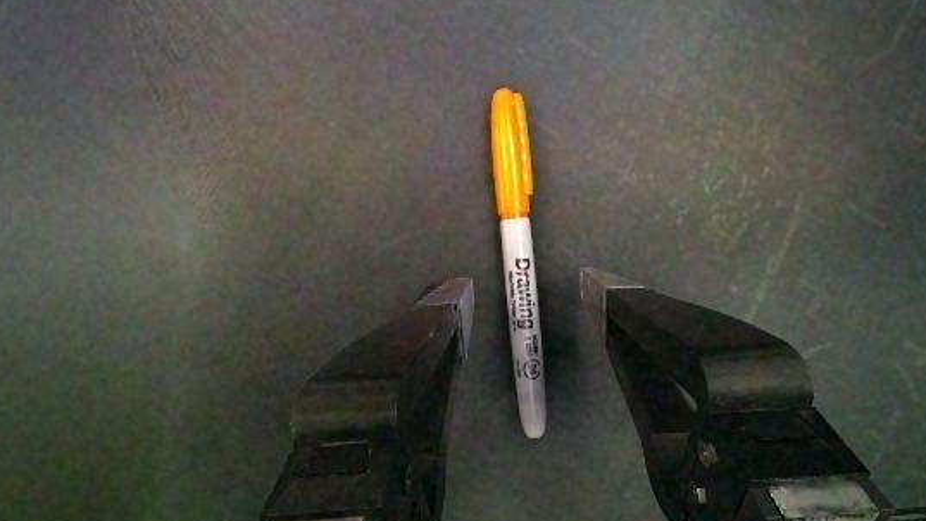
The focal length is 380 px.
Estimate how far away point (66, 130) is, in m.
0.157
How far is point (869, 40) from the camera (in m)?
0.167
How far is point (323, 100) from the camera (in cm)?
16.0
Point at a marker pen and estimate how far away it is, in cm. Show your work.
Pixel: (514, 276)
Edge pixels: (514, 212), (535, 437)
Size in pixels = √((535 - 514)² + (437 - 212)²) = 226 px
Physical size ≈ 8.7 cm
Distance = focal length · physical size / size in pixels = 380 · 8.7 / 226 = 14.6 cm
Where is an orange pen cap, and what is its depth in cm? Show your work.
Pixel: (514, 123)
Edge pixels: (505, 89), (516, 211)
Size in pixels = √((516 - 505)² + (211 - 89)²) = 122 px
Physical size ≈ 4.9 cm
Distance = focal length · physical size / size in pixels = 380 · 4.9 / 122 = 15.3 cm
